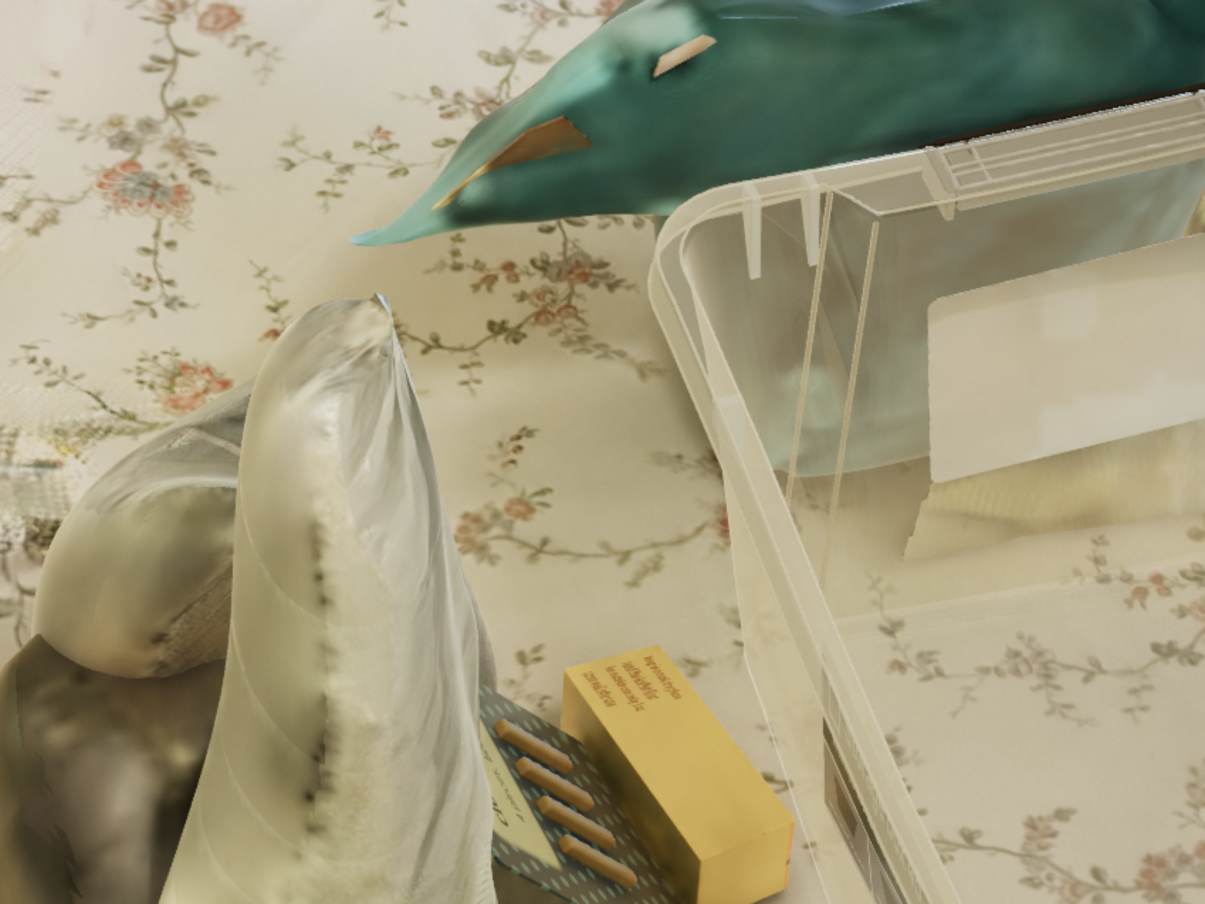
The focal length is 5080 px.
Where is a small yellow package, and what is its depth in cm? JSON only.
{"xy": [687, 757], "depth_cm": 206.0}
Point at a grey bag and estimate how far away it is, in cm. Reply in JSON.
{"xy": [281, 619], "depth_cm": 179.7}
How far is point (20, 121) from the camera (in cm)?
234.9
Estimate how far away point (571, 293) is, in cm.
230.8
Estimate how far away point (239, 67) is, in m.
2.390
